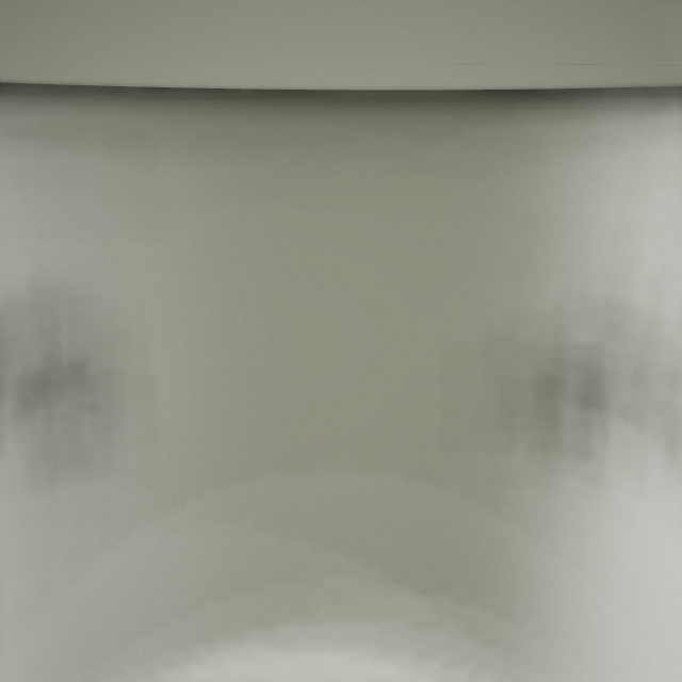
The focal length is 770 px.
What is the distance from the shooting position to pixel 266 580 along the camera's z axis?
8.6 cm

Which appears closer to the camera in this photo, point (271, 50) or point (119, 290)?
point (271, 50)

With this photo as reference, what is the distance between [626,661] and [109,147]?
6.8 centimetres

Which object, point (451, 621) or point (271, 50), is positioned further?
point (451, 621)

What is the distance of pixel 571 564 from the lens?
0.076 metres

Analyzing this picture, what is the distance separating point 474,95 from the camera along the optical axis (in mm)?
70

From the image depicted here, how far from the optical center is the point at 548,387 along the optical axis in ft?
0.241

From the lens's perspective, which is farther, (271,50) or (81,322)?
(81,322)

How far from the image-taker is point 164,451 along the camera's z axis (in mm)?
78

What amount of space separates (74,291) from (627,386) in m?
0.050

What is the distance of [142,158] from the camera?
7.0cm

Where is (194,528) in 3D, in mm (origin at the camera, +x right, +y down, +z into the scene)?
(-16, 20, 82)

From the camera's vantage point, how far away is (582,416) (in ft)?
0.236

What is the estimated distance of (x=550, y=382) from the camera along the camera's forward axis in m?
0.073

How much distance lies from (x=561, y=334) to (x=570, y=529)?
20mm

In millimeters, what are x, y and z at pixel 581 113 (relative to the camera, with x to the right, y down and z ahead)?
(21, -20, 66)

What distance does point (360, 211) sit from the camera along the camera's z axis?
75mm

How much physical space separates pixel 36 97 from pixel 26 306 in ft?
0.058

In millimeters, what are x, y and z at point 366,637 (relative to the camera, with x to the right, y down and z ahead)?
(3, 34, 89)

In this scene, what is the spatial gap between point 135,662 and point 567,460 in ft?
0.165
